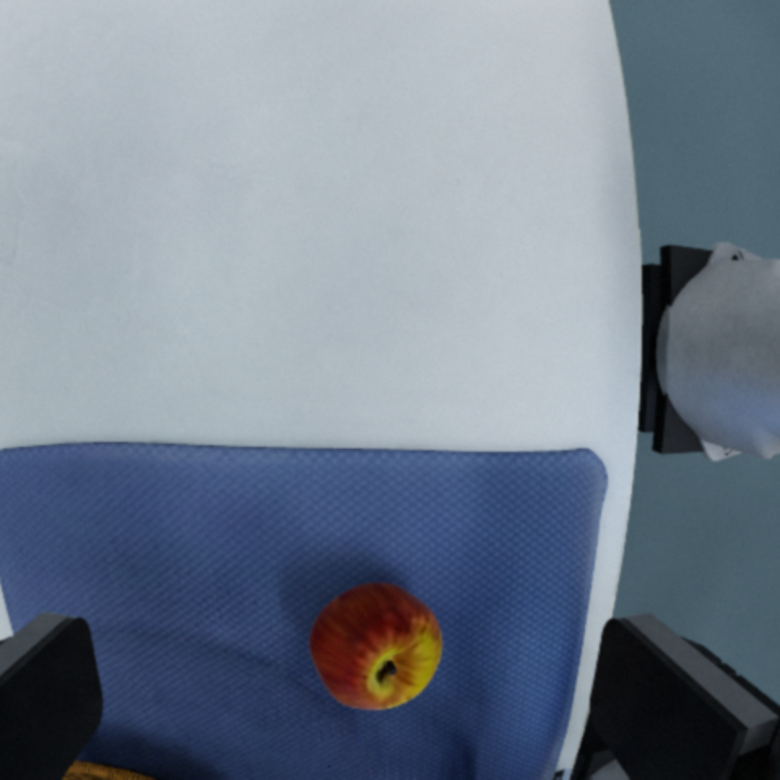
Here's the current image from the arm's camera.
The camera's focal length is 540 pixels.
You point straight at the apple after moving 16 millimeters right and 107 millimeters down.
The distance separating the spot at [446, 616] from the fingertips is 277 millimeters.
Relative to my fingers, the spot at [96, 246] is on my left.
Looking through the camera, the apple is about 259 millimeters away.
For the fingertips to be even with the spot at [96, 246], the arm must advance 224 millimeters.
Depth-wise, along the approach, the spot at [270, 93] lies in front of the fingers by 216 millimeters.
Aligning the claw with the spot at [270, 93] in the gripper's frame takes 48 millimeters left and 221 millimeters up.
